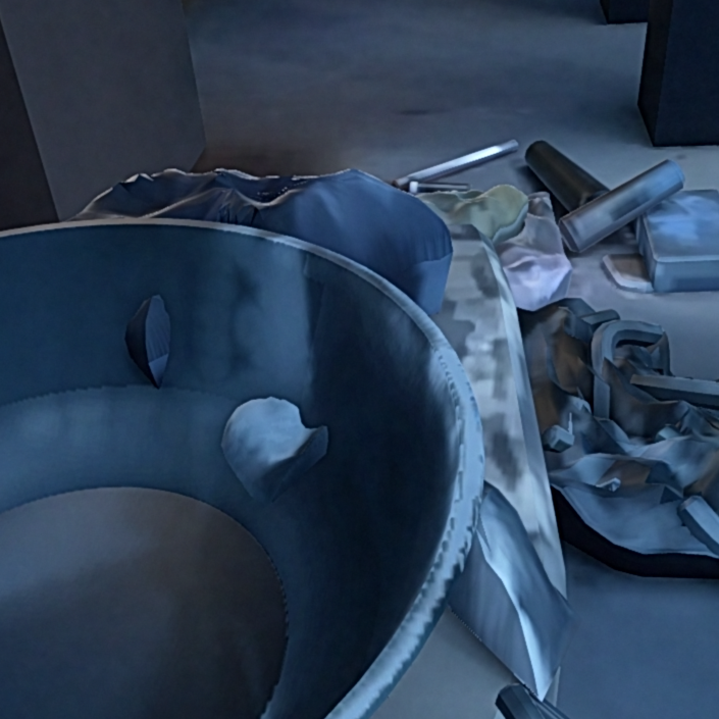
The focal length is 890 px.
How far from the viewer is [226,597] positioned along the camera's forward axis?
371mm

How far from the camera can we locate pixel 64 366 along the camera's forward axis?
44.2 cm

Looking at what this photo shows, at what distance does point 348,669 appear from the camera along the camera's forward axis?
305 millimetres

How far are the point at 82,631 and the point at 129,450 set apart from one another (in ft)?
0.33

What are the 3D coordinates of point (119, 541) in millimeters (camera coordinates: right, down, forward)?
(-110, 83, 402)

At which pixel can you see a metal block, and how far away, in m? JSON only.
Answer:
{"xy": [698, 245], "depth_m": 0.782}

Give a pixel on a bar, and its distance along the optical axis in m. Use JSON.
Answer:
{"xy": [443, 170], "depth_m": 1.009}

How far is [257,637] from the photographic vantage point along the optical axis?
0.35 m

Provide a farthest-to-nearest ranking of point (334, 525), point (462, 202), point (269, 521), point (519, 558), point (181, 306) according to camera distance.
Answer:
1. point (462, 202)
2. point (181, 306)
3. point (269, 521)
4. point (334, 525)
5. point (519, 558)

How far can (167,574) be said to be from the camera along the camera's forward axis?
0.38 meters

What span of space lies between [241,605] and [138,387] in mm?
133

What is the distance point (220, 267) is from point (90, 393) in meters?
0.10

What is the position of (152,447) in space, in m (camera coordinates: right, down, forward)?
(-0.102, 0.043, 0.435)

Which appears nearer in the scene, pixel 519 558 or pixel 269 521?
pixel 519 558

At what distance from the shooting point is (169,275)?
16.82 inches

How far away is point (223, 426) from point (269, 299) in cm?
6.8

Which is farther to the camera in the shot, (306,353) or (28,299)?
(28,299)

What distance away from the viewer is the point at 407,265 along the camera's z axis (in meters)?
0.52

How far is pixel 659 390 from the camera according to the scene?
60.5cm
